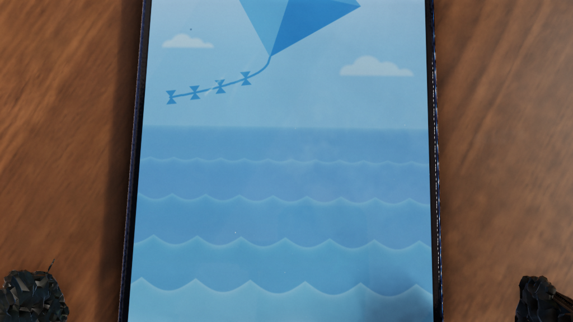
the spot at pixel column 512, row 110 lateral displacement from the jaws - right 0.060 m
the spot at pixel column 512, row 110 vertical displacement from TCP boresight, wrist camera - up 0.021 m
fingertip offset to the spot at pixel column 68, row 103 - left 0.059 m, up 0.023 m, forward 0.048 m
